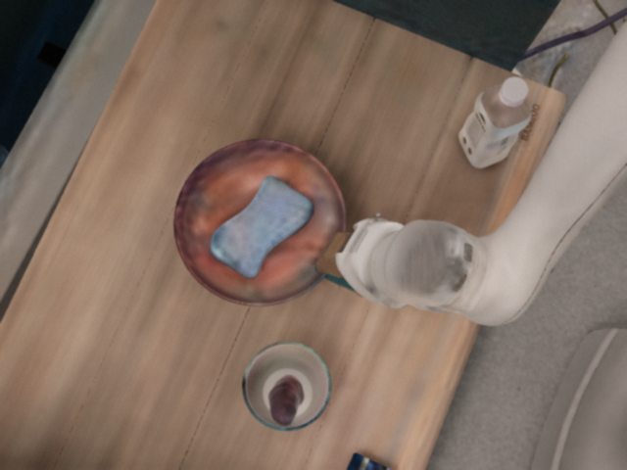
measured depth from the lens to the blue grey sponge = 1.2 metres.
